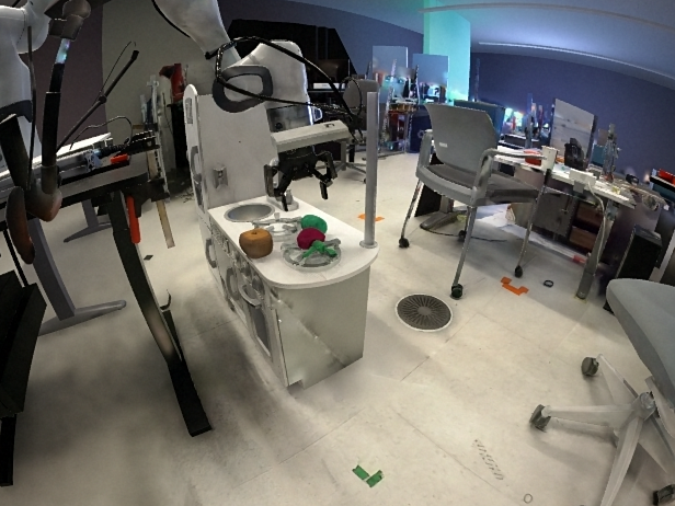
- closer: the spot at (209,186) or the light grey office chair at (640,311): The light grey office chair at (640,311).
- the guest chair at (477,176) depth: 105.0 centimetres.
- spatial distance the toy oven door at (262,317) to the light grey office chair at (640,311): 96.3 centimetres.
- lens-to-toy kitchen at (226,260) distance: 90.2 centimetres.
